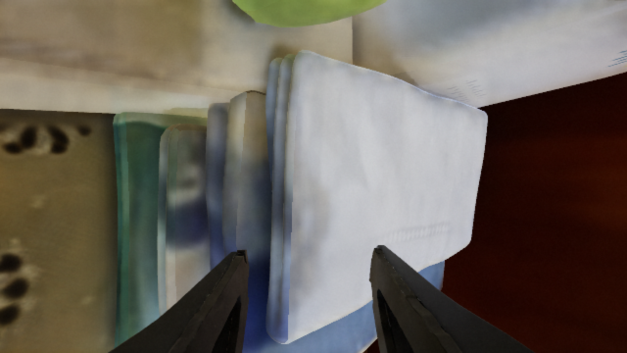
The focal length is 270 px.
fingertips nearer point (490, 72) or the white towel at (386, 145) = the white towel at (386, 145)
tool-frame planar end effector move to point (238, 108) = left: 2.9 centimetres and up: 4.1 centimetres
sideways alignment to point (70, 163) = left: 11.7 centimetres
EE-frame vertical error point (70, 163) = up: 1.2 centimetres
point (70, 163) offset from fingertips along pointing direction = 5.7 centimetres
